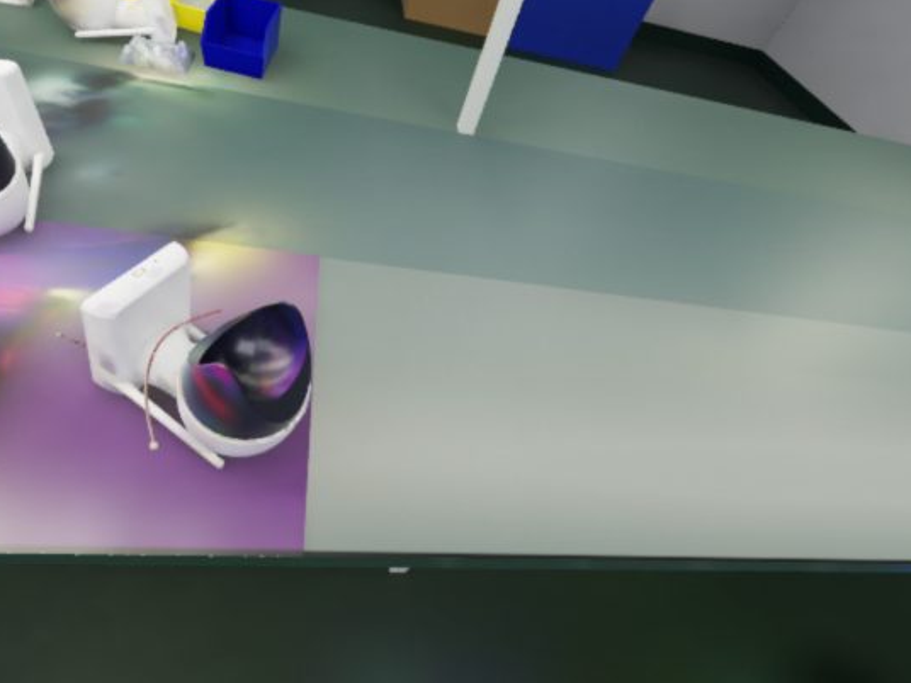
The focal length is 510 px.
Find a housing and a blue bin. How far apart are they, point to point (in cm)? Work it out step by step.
Housing: at (238, 393), depth: about 38.2 cm
Blue bin: at (230, 16), depth: about 101.4 cm
Difference in the image plane: about 70.8 cm
Depth difference = 101.4 - 38.2 = 63.2 cm
Total distance = sqrt(difference in the image plane^2 + depth difference^2) = sqrt(70.8^2 + 63.2^2) = 94.9 cm
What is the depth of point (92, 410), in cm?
49.2
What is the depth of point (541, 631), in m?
1.162
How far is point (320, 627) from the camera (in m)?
1.072
